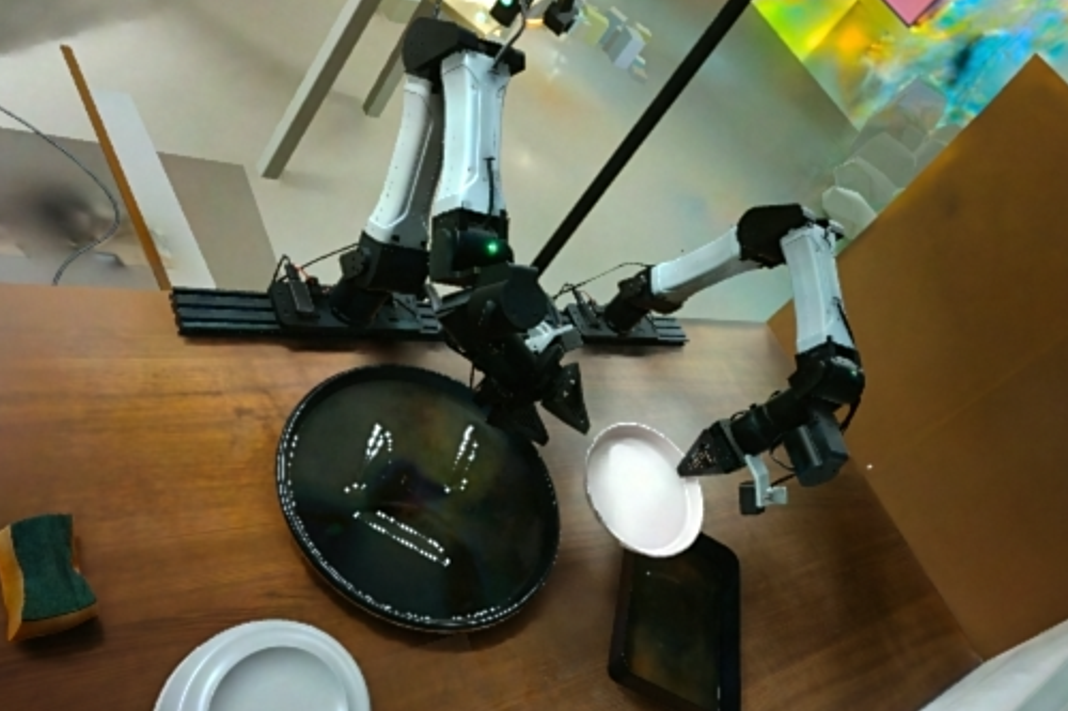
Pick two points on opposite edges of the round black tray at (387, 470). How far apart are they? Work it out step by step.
True size ≈ 35.7 cm
Edge pixels: (303, 396), (527, 602)
Size in pixels = √((527 − 303)² + (602 − 396)²) = 304 px
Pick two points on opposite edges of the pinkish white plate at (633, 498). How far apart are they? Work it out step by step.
True size ≈ 18.5 cm
Edge pixels: (607, 427), (675, 552)
Size in pixels = √((675 − 607)² + (552 − 427)²) = 142 px
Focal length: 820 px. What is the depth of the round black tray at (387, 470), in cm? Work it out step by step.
Distance from the camera = focal length × true size / size in pixels = 820 × 35.7 / 304 = 96.3 cm
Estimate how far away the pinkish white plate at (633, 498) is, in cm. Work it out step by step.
Distance from the camera = focal length × true size / size in pixels = 820 × 18.5 / 142 = 106.8 cm
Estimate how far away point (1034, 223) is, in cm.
150.6
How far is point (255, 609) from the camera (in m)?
0.79
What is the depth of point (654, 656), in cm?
105.1
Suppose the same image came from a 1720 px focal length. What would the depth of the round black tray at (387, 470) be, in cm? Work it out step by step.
Distance from the camera = focal length × true size / size in pixels = 1720 × 35.7 / 304 = 202.0 cm
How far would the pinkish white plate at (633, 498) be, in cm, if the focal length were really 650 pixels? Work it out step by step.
Distance from the camera = focal length × true size / size in pixels = 650 × 18.5 / 142 = 84.7 cm
